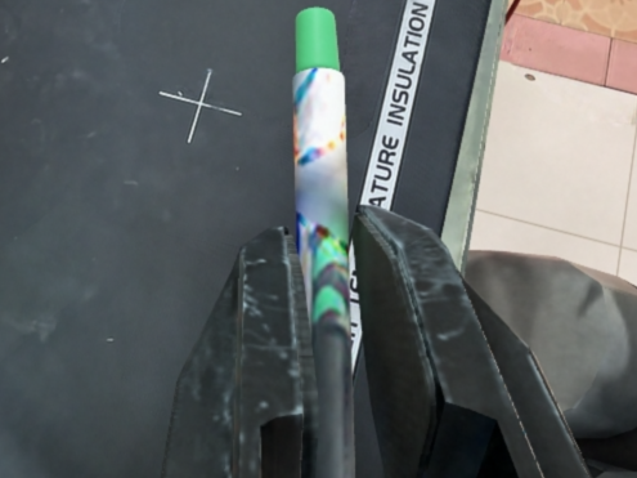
The spot at column 573, row 296 is at a depth of 29.3cm.
The estimated distance from the spot at column 559, row 412 to the spot at column 79, row 330 is 12.8cm.
In this image, the depth of the spot at column 101, row 101 is roughly 16.4cm.
